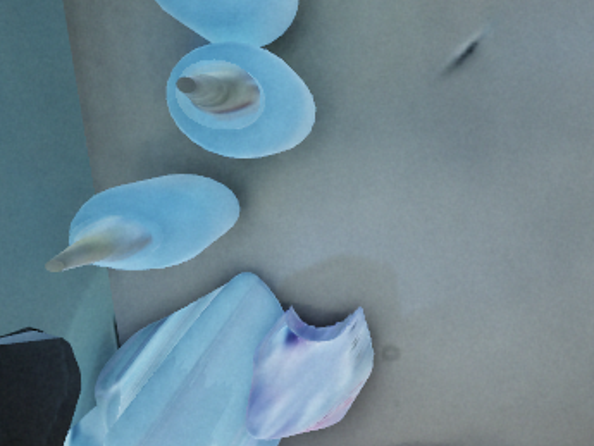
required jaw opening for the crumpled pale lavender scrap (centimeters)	4.3
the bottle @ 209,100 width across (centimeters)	3.1
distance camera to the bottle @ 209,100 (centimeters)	14.5
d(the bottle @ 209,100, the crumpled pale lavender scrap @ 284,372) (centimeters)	11.9
